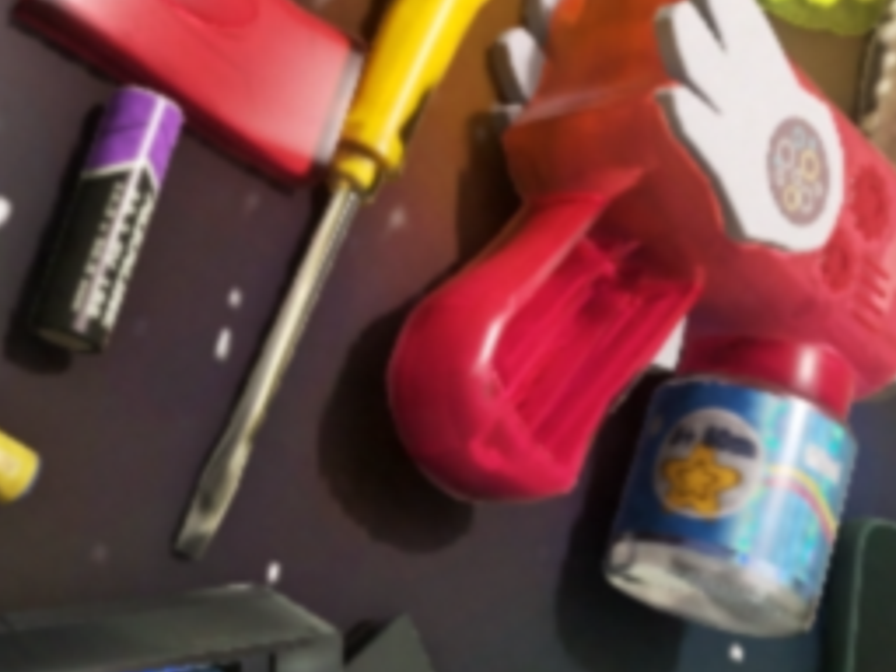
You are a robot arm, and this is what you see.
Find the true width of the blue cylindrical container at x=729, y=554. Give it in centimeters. 5.2 cm
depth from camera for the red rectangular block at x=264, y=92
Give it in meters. 0.305 m
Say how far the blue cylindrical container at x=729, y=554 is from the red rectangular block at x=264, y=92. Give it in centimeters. 15.0 cm
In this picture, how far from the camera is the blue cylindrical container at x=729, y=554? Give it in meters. 0.347 m
